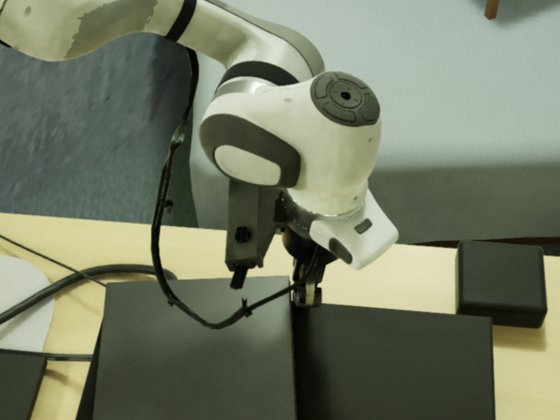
the surface at x=510, y=17 depth (from camera)	212.8 centimeters
the surface at x=375, y=64 camera depth	202.5 centimeters
farther object (the surface at x=45, y=4 | the surface at x=251, y=379)	the surface at x=251, y=379
the surface at x=85, y=356 z-depth	118.1 centimeters
